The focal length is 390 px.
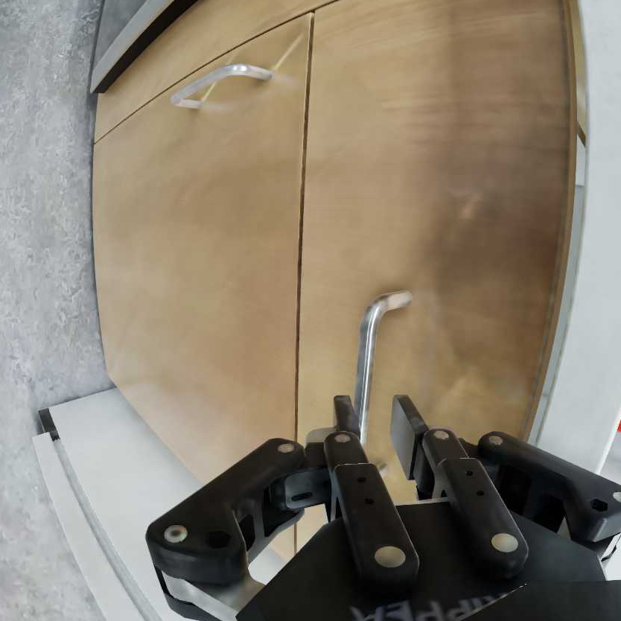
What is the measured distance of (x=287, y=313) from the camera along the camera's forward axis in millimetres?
258

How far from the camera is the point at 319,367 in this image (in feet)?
0.787

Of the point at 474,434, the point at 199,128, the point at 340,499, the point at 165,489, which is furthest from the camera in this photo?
the point at 165,489

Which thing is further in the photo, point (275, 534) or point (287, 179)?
point (287, 179)

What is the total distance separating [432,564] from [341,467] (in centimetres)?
3.6

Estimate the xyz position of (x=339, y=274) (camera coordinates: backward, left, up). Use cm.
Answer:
(-21.7, -1.6, 2.0)

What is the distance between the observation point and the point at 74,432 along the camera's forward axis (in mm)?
629

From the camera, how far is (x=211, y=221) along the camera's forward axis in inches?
12.34

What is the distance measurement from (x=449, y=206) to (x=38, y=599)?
4.305 feet

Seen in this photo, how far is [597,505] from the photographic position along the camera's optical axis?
7.7 centimetres

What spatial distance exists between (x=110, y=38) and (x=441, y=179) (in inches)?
22.89

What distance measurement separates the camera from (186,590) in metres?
0.070

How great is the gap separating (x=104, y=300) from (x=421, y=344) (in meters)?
0.617

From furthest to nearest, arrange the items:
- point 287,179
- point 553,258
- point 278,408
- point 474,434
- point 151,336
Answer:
point 151,336 → point 278,408 → point 287,179 → point 474,434 → point 553,258

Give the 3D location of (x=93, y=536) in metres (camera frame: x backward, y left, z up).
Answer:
(-0.399, 0.290, -0.290)

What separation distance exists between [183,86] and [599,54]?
1.156 ft

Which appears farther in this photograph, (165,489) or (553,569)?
(165,489)

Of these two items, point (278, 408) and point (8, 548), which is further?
point (8, 548)

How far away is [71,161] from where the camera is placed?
0.667m

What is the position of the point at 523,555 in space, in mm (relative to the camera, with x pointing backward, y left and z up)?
(-60, -43, -49)

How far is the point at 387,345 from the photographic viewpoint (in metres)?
0.199

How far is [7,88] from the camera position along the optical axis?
524 millimetres

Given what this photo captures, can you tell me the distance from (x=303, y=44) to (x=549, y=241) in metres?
0.190
